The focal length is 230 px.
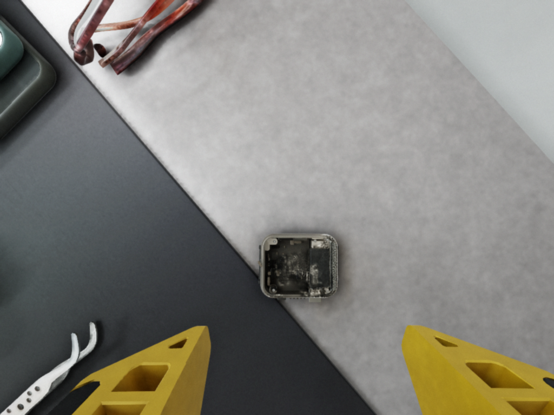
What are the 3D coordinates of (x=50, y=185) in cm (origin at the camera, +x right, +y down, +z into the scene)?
(-13.8, -1.3, 14.0)

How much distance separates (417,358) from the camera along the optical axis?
0.083 metres

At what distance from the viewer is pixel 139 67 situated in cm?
14.4

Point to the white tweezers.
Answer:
[50, 377]

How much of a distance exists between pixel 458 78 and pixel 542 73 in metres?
0.064

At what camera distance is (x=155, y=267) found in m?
0.139

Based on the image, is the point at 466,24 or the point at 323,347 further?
the point at 466,24

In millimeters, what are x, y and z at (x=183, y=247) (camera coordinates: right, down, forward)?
(-56, 24, 139)

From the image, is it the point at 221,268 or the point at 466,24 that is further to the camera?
the point at 466,24

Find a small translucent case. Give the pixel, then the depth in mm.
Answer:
(278,262), 136 mm

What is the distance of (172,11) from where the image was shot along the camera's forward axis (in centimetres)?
14.4

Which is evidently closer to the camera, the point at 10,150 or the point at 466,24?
the point at 10,150

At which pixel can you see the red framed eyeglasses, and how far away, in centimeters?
(81,24), 12.5 centimeters

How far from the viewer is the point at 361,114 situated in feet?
0.465

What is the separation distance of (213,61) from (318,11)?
7.2 centimetres

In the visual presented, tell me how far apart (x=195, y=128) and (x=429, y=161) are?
145 millimetres

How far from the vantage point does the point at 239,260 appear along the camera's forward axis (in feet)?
0.455

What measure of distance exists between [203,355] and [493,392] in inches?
3.31

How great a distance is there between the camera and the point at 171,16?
5.54 inches

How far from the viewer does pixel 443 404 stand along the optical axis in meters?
0.069
